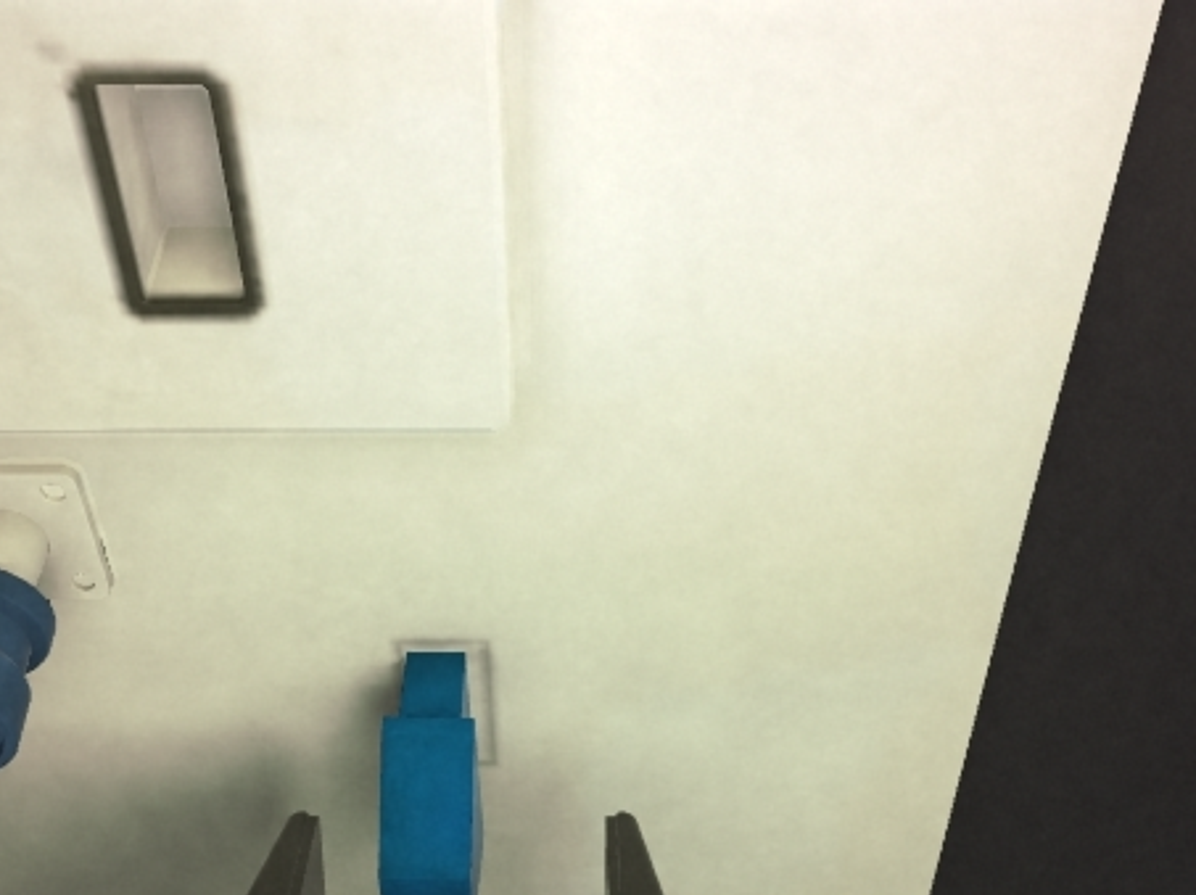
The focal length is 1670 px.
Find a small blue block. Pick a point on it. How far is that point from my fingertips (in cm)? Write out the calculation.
Where the fingertips would meet: pixel (464, 859), depth ≈ 17.2 cm
Small blue block: pixel (434, 764), depth ≈ 16.8 cm
Forward = object depth - fingertip depth = 16.8 - 17.2 = -0.4 cm
Right of the fingertips ≈ -0.3 cm
Down from the fingertips ≈ -1.1 cm
Straight-line distance = √(forward² + right² + down²) = √((-0.4)² + (-0.3)² + (-1.1)²) = 1.2 cm
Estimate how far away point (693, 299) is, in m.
0.15
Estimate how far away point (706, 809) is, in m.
0.20
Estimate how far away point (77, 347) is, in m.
0.14
